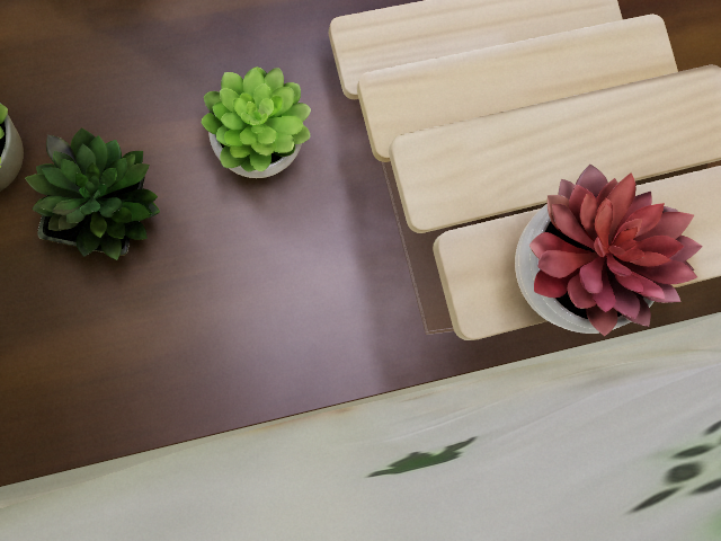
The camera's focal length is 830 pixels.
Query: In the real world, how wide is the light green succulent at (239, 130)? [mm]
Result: 64 mm
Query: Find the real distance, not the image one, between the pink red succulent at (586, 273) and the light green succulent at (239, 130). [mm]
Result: 270 mm
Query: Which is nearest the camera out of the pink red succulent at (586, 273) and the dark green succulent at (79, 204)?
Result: the pink red succulent
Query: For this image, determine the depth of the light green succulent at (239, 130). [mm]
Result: 530 mm
